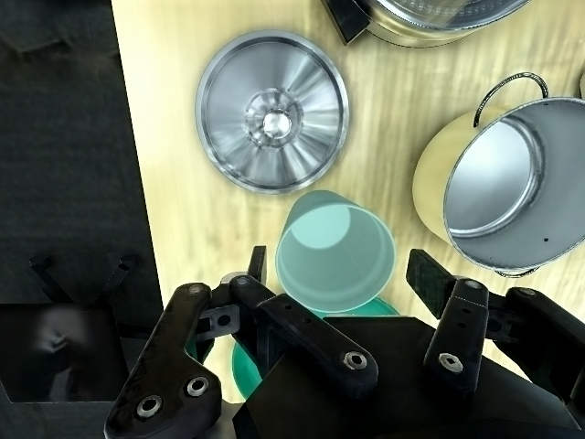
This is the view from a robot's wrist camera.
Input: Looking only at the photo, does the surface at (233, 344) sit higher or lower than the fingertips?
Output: Lower.
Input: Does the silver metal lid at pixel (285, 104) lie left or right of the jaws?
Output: Left.
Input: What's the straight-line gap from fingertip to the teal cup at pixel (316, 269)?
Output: ~5 cm.
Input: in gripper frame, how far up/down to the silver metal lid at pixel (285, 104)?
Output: Up: 9 cm.
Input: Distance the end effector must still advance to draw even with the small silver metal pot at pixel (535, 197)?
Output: ~7 cm.
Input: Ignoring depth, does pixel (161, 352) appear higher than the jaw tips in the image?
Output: No.
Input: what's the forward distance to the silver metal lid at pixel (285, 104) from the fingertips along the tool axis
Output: ~6 cm.
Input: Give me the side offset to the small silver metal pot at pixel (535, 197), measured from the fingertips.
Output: Right: 19 cm.
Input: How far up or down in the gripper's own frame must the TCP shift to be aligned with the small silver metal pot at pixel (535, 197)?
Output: Up: 2 cm.
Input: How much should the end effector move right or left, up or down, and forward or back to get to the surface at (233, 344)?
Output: Left: 9 cm, down: 14 cm and forward: 7 cm.
